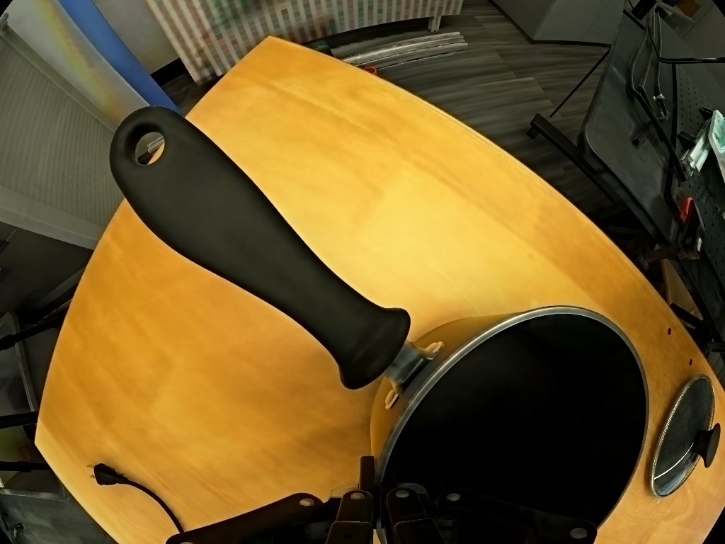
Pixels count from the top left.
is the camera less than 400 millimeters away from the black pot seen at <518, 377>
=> Yes.
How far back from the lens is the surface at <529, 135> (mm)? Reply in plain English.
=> 1014 millimeters, roughly.
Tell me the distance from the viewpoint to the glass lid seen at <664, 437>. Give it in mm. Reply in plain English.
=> About 184 millimeters.
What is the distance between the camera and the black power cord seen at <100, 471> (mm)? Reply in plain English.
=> 175 millimeters.
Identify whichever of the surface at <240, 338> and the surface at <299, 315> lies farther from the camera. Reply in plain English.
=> That would be the surface at <240, 338>.
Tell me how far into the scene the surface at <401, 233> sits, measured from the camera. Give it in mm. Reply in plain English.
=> 226 millimeters or so.
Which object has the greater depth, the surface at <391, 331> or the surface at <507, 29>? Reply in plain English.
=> Farther: the surface at <507, 29>
